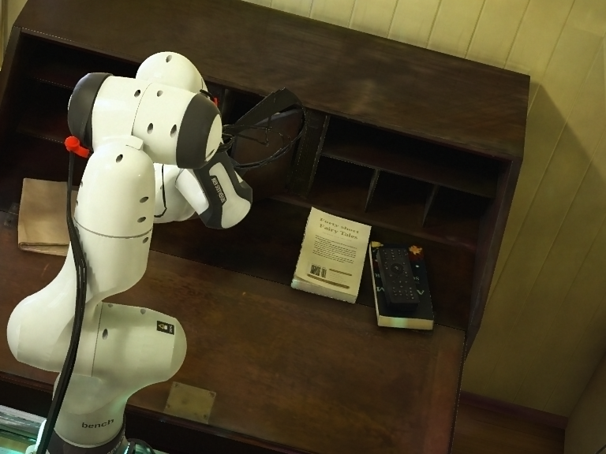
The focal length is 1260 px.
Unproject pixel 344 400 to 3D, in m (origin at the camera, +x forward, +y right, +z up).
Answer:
(2.277, 0.075, -0.315)

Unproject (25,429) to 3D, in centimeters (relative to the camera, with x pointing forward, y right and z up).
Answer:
(210.5, -46.3, -33.8)

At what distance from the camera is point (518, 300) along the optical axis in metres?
3.078

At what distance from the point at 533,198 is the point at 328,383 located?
2.655 ft

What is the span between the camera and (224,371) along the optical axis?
227.4 cm

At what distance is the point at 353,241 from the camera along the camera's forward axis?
2.492m

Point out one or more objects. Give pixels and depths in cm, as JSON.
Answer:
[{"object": "remote control", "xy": [403, 288], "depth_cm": 238.1}, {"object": "black thick book", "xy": [387, 318], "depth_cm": 236.2}, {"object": "cream book", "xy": [327, 245], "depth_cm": 246.7}]

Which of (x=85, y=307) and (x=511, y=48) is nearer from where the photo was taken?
(x=85, y=307)

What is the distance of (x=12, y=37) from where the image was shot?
2396mm

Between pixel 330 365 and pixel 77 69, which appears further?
pixel 77 69

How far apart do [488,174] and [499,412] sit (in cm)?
102.0

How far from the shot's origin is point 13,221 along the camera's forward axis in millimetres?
2395

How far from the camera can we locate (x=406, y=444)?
2245 mm

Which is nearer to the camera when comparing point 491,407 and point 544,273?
point 544,273

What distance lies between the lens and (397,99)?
2453mm

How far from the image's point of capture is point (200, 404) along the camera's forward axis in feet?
7.305

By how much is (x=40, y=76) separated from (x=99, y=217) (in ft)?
2.902

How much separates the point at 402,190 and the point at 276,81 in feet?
1.307
